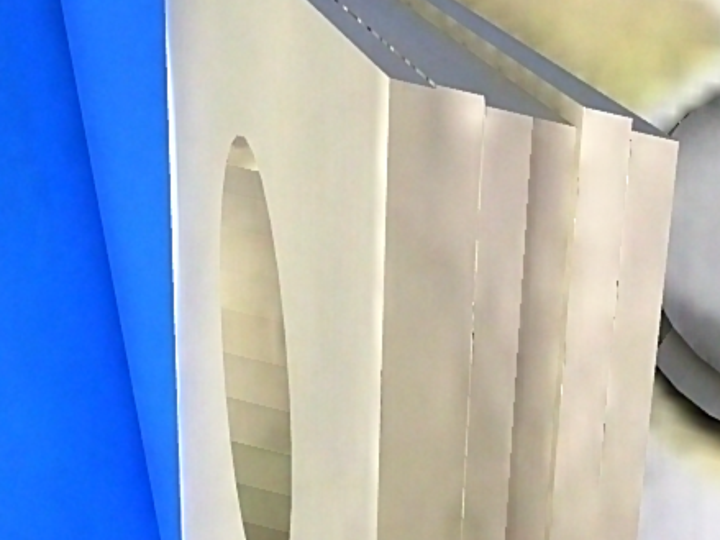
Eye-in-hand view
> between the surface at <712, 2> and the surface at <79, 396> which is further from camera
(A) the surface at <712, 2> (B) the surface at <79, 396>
B
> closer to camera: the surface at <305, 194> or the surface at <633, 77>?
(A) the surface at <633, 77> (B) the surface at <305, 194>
B
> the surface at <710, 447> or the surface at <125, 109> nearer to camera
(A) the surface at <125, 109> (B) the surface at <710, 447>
B
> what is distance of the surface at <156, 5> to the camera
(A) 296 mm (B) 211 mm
A
